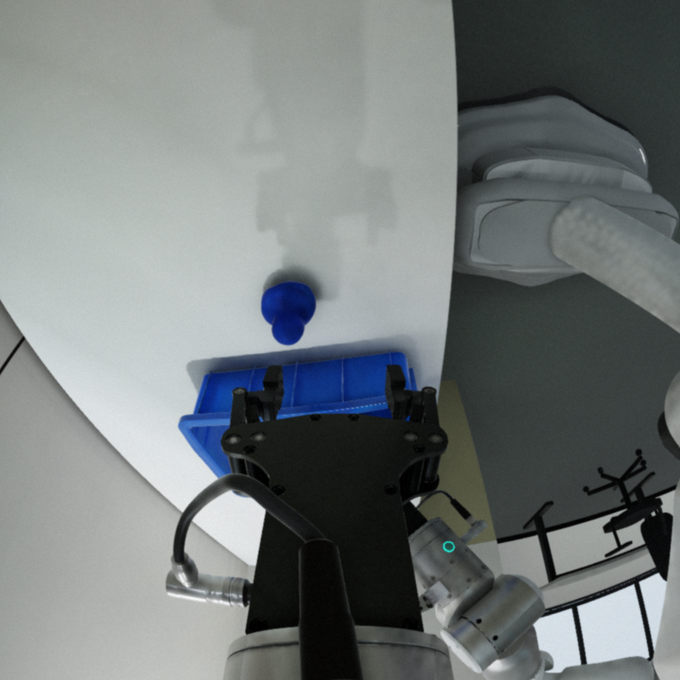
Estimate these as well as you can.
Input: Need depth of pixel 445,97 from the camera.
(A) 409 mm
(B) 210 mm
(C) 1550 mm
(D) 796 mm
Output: (B) 210 mm
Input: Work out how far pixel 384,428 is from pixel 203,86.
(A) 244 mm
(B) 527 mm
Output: (A) 244 mm
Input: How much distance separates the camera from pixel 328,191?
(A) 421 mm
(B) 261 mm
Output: (B) 261 mm
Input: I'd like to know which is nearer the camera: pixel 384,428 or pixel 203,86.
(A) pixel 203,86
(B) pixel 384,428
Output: (B) pixel 384,428
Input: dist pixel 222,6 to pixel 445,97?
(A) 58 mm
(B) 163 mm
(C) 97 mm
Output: (B) 163 mm
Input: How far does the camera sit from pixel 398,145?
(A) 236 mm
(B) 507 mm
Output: (A) 236 mm
